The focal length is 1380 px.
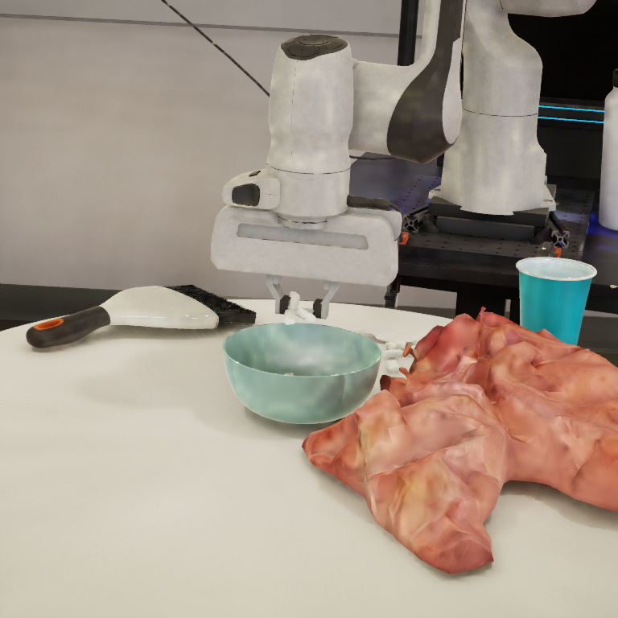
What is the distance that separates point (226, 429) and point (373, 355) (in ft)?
0.613

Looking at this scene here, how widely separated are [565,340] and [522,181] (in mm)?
404

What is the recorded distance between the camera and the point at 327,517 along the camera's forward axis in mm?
1261

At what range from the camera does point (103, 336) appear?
1.695m

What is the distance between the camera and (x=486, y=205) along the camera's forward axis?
1985 mm

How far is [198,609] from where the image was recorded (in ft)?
3.606

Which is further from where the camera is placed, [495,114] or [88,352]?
[495,114]

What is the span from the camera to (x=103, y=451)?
4.517 ft

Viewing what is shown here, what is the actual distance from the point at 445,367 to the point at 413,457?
196 millimetres

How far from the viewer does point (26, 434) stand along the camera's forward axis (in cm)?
140.7

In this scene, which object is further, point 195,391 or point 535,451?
point 195,391

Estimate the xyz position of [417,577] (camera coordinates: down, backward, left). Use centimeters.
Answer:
(22.6, -116.5, -9.1)

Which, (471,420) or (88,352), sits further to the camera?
(88,352)

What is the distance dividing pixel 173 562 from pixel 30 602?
130mm

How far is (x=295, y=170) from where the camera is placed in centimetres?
141.8

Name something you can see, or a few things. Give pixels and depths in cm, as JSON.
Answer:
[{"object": "teal bowl", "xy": [278, 351], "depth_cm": 156.4}, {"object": "red cloth", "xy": [563, 435], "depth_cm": 130.4}, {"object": "white brush", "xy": [181, 309], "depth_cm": 170.7}]

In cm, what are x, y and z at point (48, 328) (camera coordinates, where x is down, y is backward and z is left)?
(2.3, -163.5, 30.7)

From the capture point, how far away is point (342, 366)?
5.097 feet
